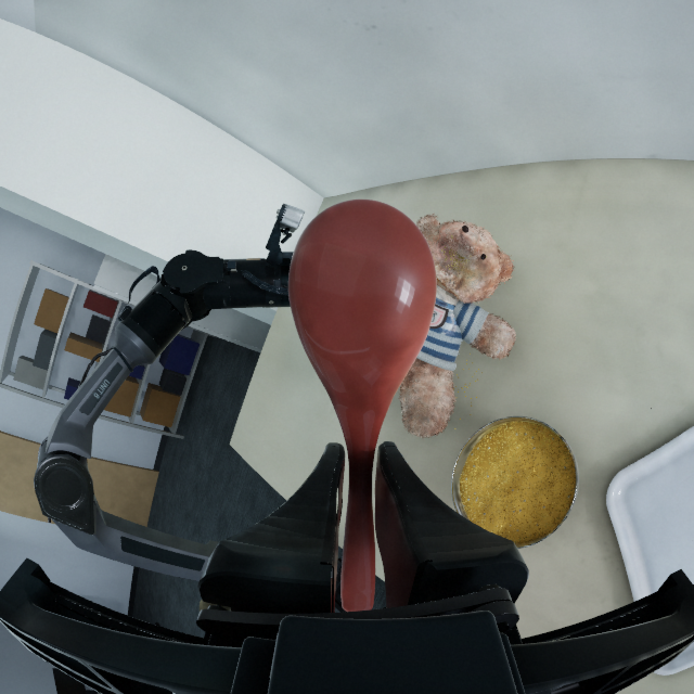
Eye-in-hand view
Can you measure the teddy bear near [466, 277] to the dark red spoon near [359, 331]? Tell me briefly.

Roughly 329 millimetres in a straight line.

From the camera, how far is the spot at [518, 129]? Answer in a sentence.

The depth is 421 millimetres.

From where this photo was taken, how far away is the dark red spoon near [359, 331]? Answer in a sentence.

I'd estimate 89 millimetres.

What is the true 3D distance from the spot at [99, 156] to the spot at [551, 247]? Tell me briefly.

Roughly 845 millimetres in a straight line.

Give me the depth of the teddy bear near [466, 277]. Answer in a sentence.

It's roughly 380 millimetres from the lens.

Estimate the camera's range to the spot at [551, 247]. Tell me briefly.

Roughly 424 millimetres.

Depth difference? the spot at [125, 191] vs. the spot at [123, 358]. Tell me briefly.

Close to 280 millimetres.

Looking at this photo, what's the depth of the spot at [575, 274]? Answer in a sentence.

The camera is 390 millimetres from the spot at [575, 274].

